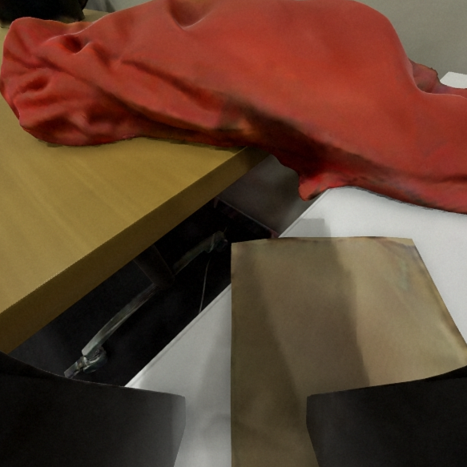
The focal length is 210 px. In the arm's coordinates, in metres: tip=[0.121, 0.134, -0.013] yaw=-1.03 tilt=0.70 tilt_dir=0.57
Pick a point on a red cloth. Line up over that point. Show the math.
Red cloth: pixel (337, 90)
Spot straight below the gripper: (246, 407)
Gap right in the image ~ 0.062 m
Gap up in the image ~ 0.164 m
Image right, in the arm's axes = (cos(yaw), sin(yaw)) = (cos(-1.03), sin(-1.03)) = (0.515, -0.857)
Image up, in the arm's axes = (-sin(yaw), cos(yaw)) = (0.857, 0.515)
Move = gap right * image right + gap up * image up = 0.062 * (0.515, -0.857) + 0.164 * (0.857, 0.515) = (0.172, 0.031) m
Goal = tip + move = (0.121, 0.134) + (0.172, 0.031) = (0.293, 0.165) m
Distance to move = sqrt(0.172**2 + 0.031**2) = 0.175 m
Lined up to begin with (within 0.02 m)? 0.175 >= 0.02, so no
